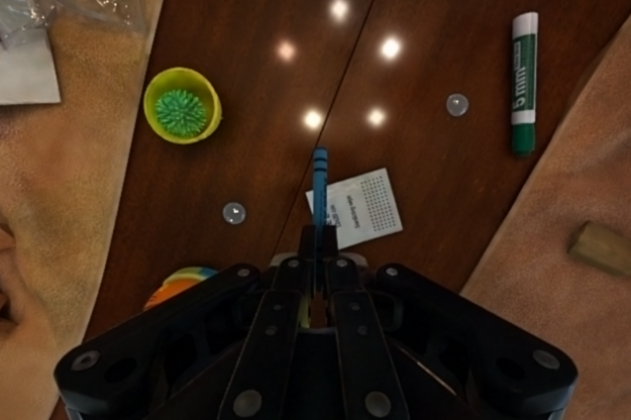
1. Move the jaws to point at the olive-green block @ (617, 261): how far each way, in inches? Round it. Use a full sentence.
Lining the jaws up with the olive-green block @ (617, 261) requires a translation of 11 inches right and 3 inches down.
2. What's the horizontal offset of the green spiky ball @ (182, 106) from the tool tip in this view, in inches? Round it. Use a full sentence.
Relative to the jaws, the side-to-side position of the green spiky ball @ (182, 106) is 4 inches left.
3. Would the jaws have to travel up or down in the wrist-cam image to be aimed directly at the green spiky ball @ (182, 106)? Use a full sentence.
In image space, the end effector points at the green spiky ball @ (182, 106) after moving up.
